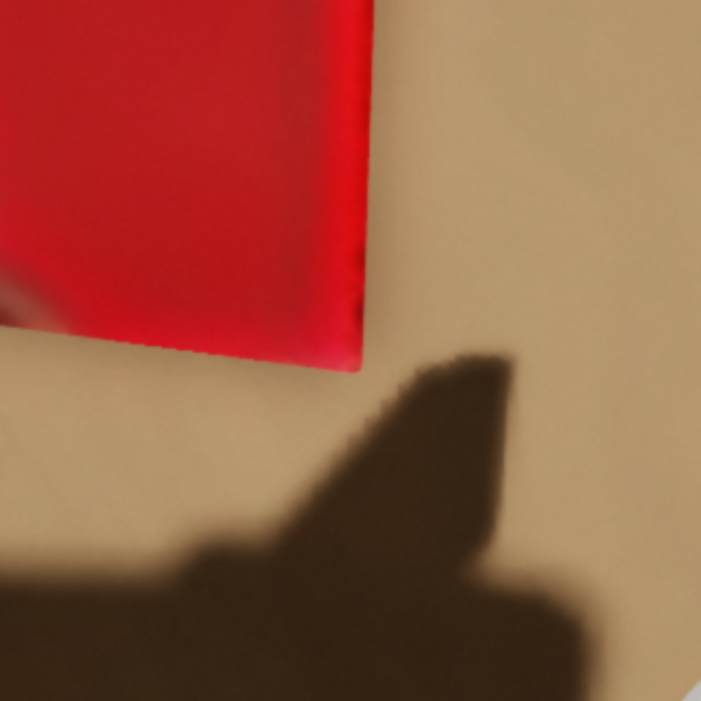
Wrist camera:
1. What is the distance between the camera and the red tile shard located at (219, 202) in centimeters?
11.3 cm
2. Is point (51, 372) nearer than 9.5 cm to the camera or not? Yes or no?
no
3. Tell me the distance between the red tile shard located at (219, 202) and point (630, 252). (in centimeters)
3.6 cm
